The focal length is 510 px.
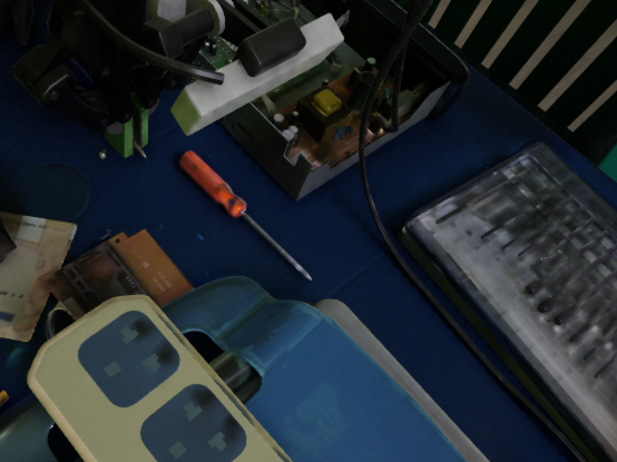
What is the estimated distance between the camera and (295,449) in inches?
9.42

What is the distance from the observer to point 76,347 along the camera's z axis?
0.201 meters

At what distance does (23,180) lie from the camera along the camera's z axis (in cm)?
32.8

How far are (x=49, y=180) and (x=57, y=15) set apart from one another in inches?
4.66

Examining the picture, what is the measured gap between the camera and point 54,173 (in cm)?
33.8

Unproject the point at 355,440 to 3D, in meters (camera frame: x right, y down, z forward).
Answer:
(0.023, 0.104, 0.251)

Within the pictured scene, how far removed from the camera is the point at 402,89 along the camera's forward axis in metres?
0.464

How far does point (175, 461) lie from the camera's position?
0.618 feet

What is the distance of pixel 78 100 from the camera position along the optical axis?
28.1 cm

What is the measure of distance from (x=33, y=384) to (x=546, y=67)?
91.8 cm

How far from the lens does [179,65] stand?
0.634ft

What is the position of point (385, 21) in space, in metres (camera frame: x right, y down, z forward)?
(0.054, -0.159, 0.447)

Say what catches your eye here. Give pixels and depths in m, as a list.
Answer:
- clear lid case (591, 272): 0.378 m
- cream card (43, 249): 0.305 m

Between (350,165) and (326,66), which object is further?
(326,66)

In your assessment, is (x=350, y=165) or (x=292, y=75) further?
(x=350, y=165)

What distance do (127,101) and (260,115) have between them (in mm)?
90

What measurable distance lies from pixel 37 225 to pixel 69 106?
0.086 m
